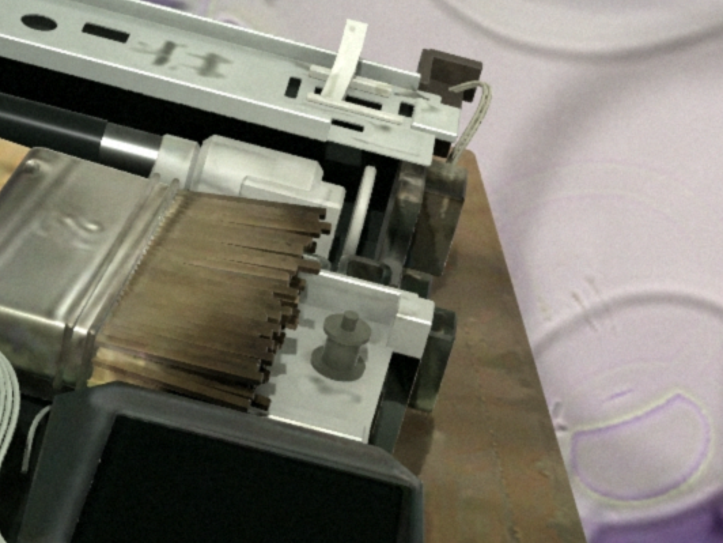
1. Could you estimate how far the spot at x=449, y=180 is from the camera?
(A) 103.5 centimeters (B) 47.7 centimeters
B
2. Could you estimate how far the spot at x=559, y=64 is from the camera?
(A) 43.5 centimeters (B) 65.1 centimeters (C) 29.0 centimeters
B
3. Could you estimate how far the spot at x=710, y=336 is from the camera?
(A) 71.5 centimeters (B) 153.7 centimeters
A
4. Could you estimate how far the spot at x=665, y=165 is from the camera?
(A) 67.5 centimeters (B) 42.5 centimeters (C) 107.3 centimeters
A
